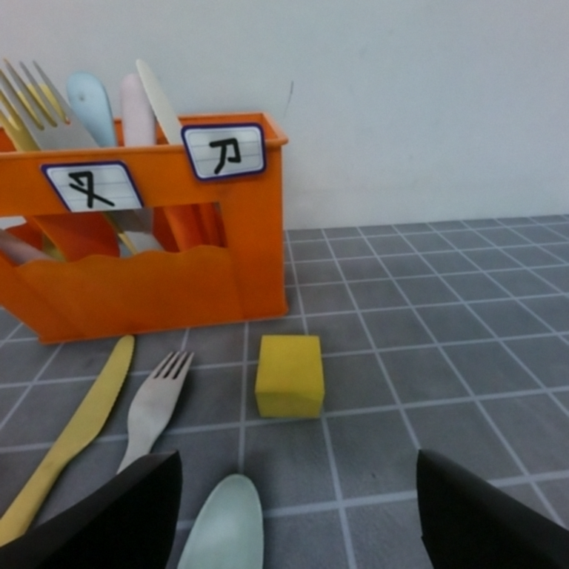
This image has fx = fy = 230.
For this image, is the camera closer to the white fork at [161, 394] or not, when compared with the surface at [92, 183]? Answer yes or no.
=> No
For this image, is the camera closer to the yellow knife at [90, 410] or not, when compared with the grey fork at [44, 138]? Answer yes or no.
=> No
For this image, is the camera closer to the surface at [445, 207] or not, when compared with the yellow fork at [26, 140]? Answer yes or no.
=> No
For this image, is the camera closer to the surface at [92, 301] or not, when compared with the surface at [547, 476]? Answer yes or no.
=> No
